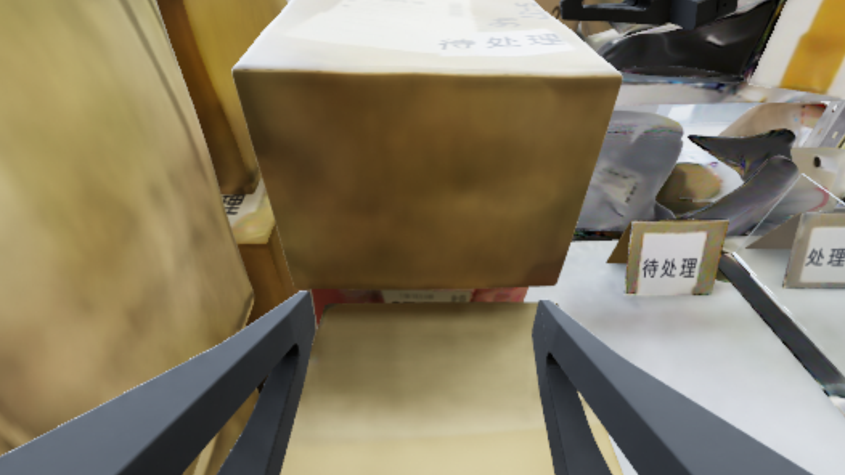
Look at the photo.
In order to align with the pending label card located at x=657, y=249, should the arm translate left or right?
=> Right
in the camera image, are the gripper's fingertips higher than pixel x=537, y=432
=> Yes
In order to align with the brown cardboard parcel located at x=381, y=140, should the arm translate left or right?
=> Left
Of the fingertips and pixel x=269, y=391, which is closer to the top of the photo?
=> The fingertips
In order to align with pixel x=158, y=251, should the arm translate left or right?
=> Left
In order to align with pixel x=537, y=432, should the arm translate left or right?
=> Right
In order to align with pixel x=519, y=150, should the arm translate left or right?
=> Right
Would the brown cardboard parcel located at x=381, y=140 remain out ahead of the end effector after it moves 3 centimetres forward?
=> Yes
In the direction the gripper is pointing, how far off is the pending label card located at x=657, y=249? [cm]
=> 30.3 centimetres
